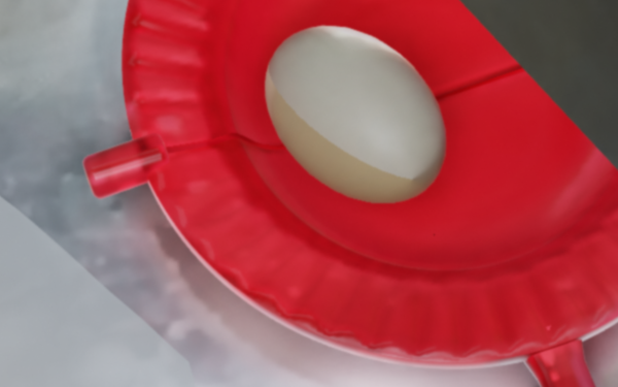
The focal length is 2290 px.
(1) Give me the range from the camera to the egg @ (x=354, y=141).
Solution: It's about 57.4cm away.
(2) Please determine how far apart the egg @ (x=354, y=141) and the spot at pixel (x=176, y=227) are.
Solution: The distance is about 5.0cm.
(3) Please give distance of the spot at pixel (x=105, y=58) from the spot at pixel (x=586, y=293).
Solution: Straight line: 15.4cm.
(4) Guess how far the spot at pixel (x=567, y=105) is from the lens.
Solution: It's roughly 20.6cm from the lens.
(5) What's the depth to the spot at pixel (x=105, y=58)?
Solution: 63.2cm or so.
(6) For this image, determine the depth of the spot at pixel (x=465, y=217).
Solution: Approximately 60.4cm.
(7) From the camera, how far is the spot at pixel (x=574, y=342)?
Solution: Approximately 56.4cm.
